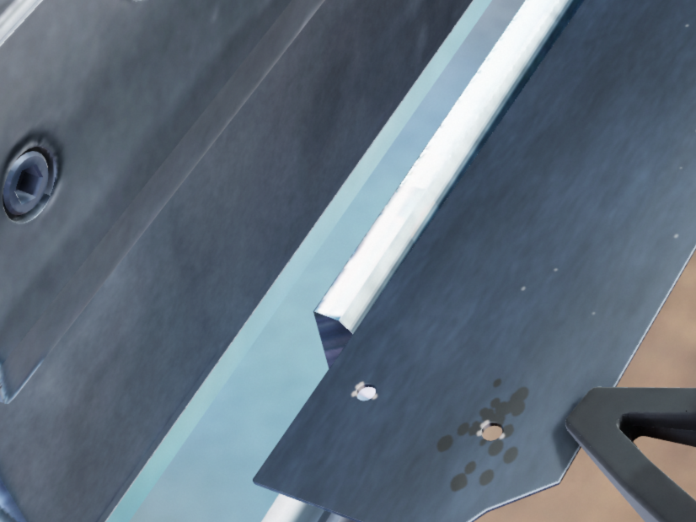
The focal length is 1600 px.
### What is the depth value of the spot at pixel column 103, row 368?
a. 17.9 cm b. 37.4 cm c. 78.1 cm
b. 37.4 cm

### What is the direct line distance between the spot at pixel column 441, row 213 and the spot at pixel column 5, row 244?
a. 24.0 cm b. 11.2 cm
a. 24.0 cm

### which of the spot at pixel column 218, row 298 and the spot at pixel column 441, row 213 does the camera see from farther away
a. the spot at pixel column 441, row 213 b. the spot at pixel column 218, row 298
a. the spot at pixel column 441, row 213

